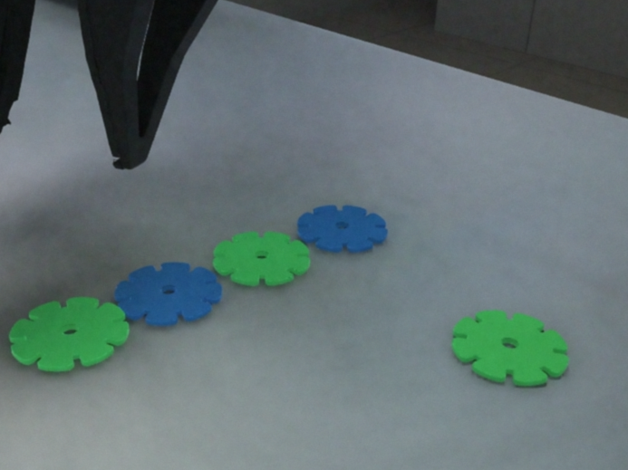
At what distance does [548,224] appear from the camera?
29.2 cm

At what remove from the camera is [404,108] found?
0.396 m

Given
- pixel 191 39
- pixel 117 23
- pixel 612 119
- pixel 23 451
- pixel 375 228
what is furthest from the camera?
pixel 612 119

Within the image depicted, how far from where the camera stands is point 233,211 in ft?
0.957

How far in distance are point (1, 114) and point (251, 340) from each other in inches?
4.67

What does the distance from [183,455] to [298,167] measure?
16.9 centimetres

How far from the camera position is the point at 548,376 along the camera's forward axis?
8.43 inches

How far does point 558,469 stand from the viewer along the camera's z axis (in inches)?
7.25

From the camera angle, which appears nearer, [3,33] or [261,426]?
[261,426]

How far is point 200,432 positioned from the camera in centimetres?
19.0

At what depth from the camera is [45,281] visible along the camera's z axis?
0.808 ft

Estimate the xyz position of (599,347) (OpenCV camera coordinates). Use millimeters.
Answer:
(84, 33, 226)

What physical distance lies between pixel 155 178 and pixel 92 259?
2.53 inches

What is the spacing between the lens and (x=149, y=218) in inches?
11.20

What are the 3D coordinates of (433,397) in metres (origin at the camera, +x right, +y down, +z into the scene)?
(0.032, 0.043, 0.205)

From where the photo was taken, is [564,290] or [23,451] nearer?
[23,451]

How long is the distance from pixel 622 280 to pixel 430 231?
0.067 m

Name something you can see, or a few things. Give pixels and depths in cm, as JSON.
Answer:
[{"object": "blue snowflake block", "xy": [132, 292], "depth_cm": 23.9}, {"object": "green snowflake block", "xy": [241, 254], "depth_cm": 26.0}]
